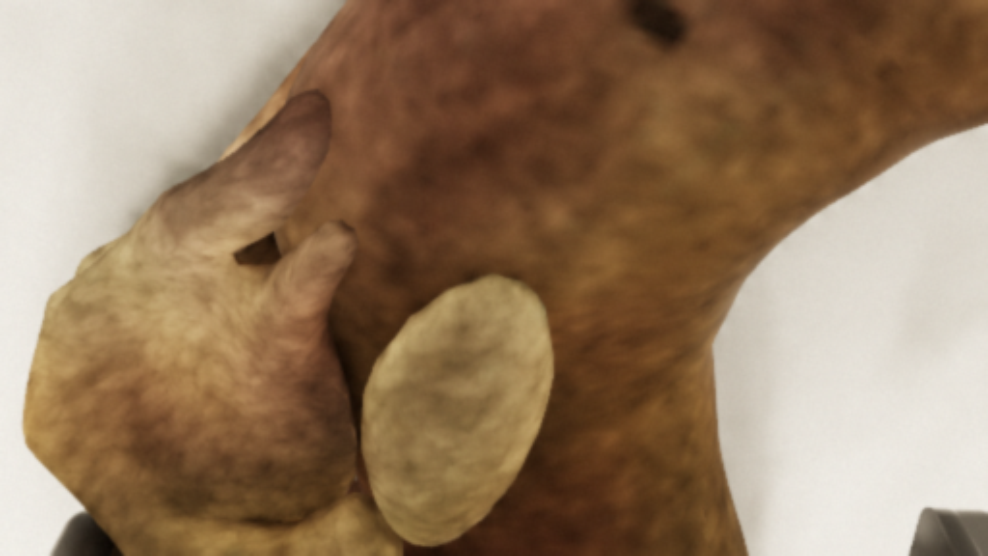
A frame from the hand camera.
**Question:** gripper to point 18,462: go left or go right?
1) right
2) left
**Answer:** 2)

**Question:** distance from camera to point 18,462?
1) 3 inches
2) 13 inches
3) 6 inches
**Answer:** 3)

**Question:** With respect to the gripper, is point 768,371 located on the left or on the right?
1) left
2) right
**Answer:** 2)

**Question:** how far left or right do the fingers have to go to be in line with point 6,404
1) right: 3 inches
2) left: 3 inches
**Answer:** 2)

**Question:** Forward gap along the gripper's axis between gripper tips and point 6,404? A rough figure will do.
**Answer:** 1 inch

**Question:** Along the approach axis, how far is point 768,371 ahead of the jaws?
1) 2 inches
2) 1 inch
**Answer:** 2)

